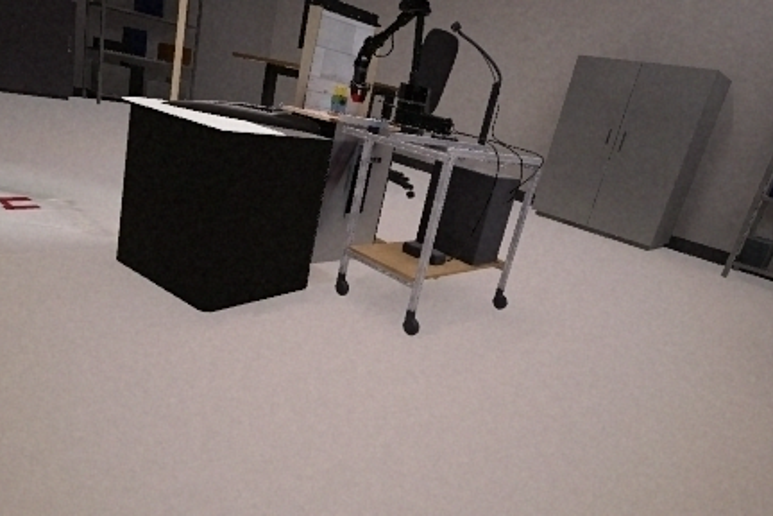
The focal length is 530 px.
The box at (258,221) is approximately 58 centimeters in width.
